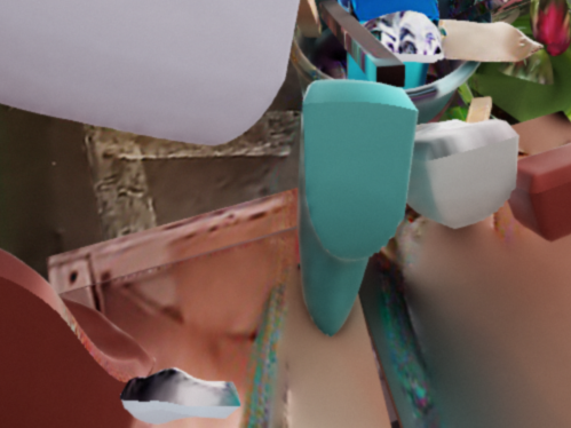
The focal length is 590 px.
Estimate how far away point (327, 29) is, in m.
0.851
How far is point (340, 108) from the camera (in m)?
0.412
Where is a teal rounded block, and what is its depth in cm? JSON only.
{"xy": [349, 220], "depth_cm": 43.2}
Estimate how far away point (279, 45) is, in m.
0.376
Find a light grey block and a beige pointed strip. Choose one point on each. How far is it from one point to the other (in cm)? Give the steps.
Light grey block: at (469, 159), depth ≈ 52.8 cm
Beige pointed strip: at (486, 44), depth ≈ 68.6 cm
Difference in the image plane ≈ 15.0 cm
Depth difference = 68.6 - 52.8 = 15.8 cm
Distance = √(difference in the image plane² + depth difference²) = √(15.0² + 15.8²) = 21.8 cm
